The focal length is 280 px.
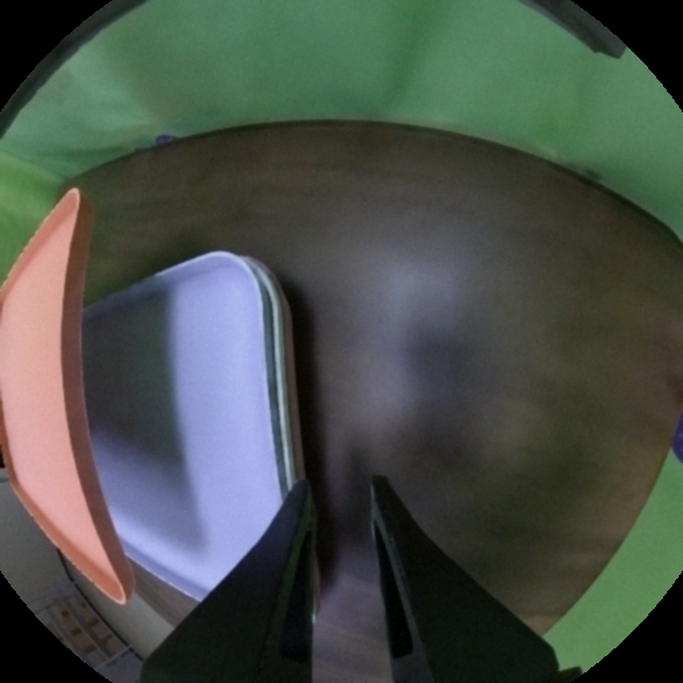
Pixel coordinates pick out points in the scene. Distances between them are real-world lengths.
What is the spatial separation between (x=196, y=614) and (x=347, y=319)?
0.13 m

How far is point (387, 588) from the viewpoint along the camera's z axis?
0.06 meters

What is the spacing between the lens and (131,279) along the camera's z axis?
0.21 m

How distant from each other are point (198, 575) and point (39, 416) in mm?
153

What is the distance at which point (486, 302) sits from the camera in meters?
0.13

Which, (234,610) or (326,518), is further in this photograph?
(326,518)

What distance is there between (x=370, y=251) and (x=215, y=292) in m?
0.08

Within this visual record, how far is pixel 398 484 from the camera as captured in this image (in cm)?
13.4

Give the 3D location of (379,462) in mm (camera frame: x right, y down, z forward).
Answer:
(20, 63, 138)

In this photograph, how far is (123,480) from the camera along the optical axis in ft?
0.52

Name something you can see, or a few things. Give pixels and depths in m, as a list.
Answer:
- orange tray (54, 368): 0.093 m

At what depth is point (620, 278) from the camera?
10.0 cm

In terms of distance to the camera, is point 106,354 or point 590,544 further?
point 106,354

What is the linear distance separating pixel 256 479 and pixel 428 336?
0.11 m

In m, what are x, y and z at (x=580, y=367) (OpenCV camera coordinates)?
(0.123, 0.013, 0.109)

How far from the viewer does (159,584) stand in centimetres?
20.0

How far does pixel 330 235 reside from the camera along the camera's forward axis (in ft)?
0.49

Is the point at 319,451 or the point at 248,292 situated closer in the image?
the point at 248,292
